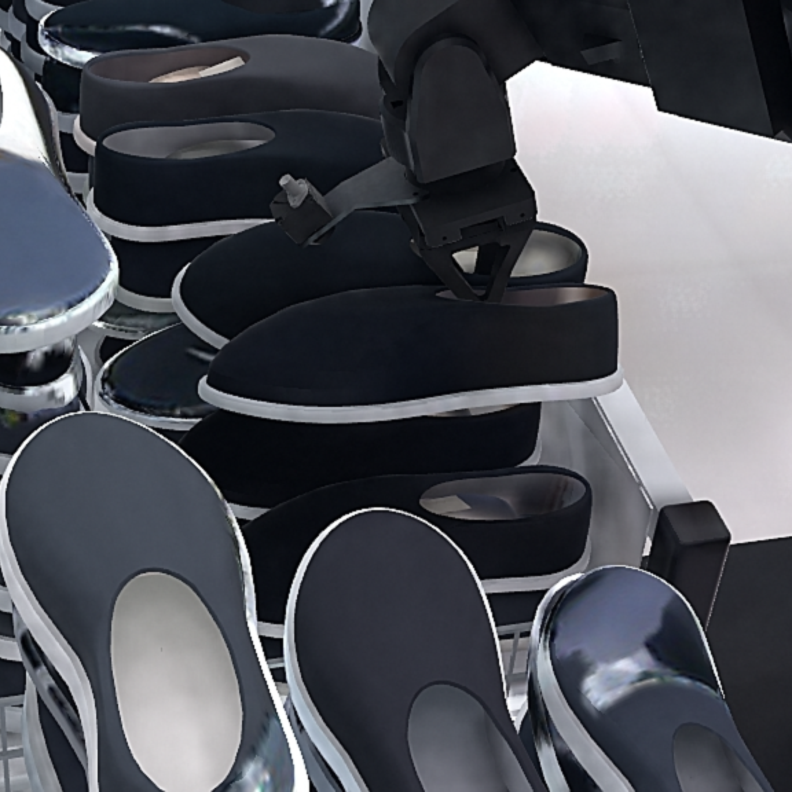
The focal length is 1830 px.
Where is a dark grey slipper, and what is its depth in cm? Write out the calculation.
Pixel: (77, 547)
Endpoints: (37, 643), (252, 585)
Size in the image = √((252 − 37)² + (643 − 585)²) = 223 px
Actual size ≈ 8.9 cm
Depth = focal length × actual size / size in the image = 1830 × 8.9 / 223 = 73.0 cm
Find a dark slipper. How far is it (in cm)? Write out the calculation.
Pixel: (630, 677)
Endpoints: (560, 734), (714, 666)
Size in the image = √((714 − 560)² + (734 − 666)²) = 168 px
Actual size ≈ 8.2 cm
Depth = focal length × actual size / size in the image = 1830 × 8.2 / 168 = 89.3 cm
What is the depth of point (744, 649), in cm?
183.3
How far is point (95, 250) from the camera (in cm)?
95.9
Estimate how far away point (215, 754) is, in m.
0.682
